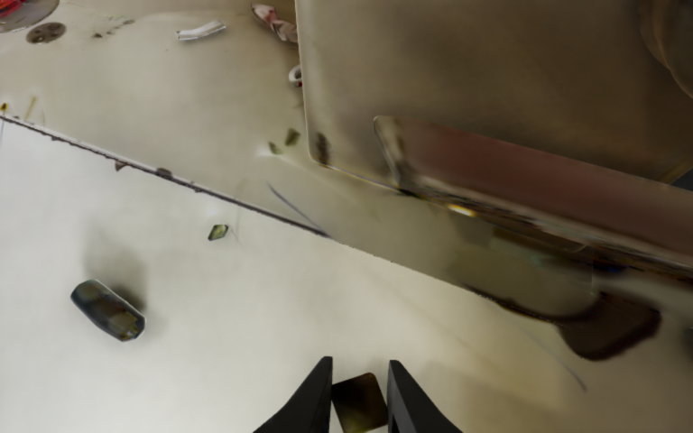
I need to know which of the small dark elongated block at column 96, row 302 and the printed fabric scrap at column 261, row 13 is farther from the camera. The printed fabric scrap is further.
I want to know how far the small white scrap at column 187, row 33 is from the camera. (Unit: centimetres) It's about 22.7 centimetres away.
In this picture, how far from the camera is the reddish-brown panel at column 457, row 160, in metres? The reddish-brown panel at column 457, row 160 sits about 0.097 metres away.
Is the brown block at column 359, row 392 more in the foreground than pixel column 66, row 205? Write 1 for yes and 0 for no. 1
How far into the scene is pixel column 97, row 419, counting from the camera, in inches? Approximately 4.7 inches.
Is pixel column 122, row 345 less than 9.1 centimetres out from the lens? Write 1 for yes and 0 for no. 0
